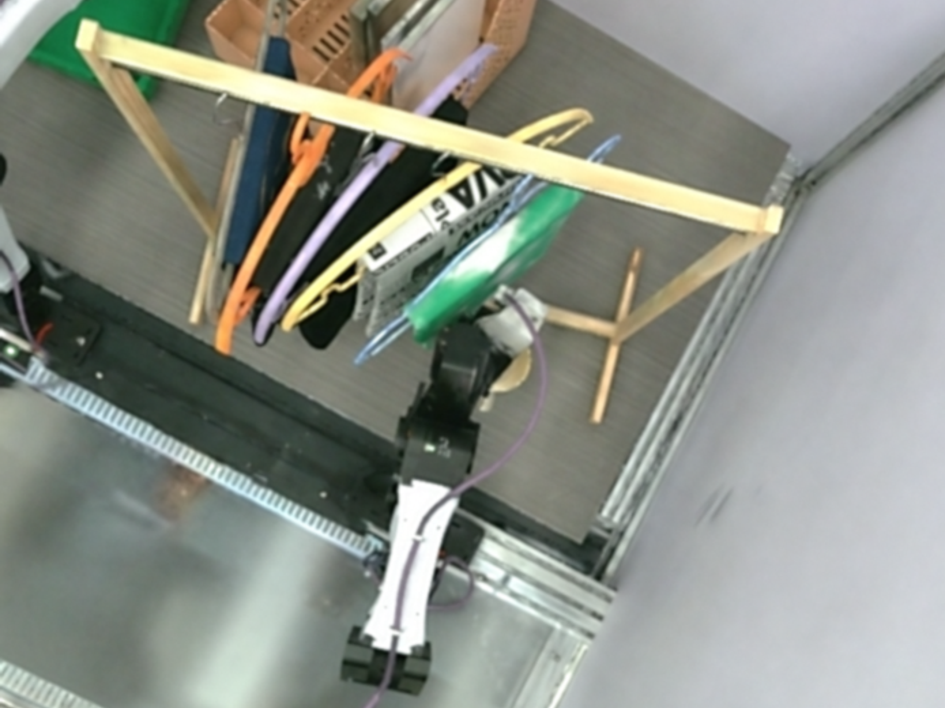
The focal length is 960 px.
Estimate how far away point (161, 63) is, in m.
0.805
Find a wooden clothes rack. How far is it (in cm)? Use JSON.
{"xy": [357, 116], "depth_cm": 82.5}
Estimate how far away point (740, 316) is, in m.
1.517
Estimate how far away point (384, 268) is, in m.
1.023
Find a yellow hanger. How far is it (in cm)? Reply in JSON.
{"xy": [375, 236], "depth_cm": 94.5}
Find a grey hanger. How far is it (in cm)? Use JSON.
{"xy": [221, 241], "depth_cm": 91.8}
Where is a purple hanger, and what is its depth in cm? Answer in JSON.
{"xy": [332, 219], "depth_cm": 94.2}
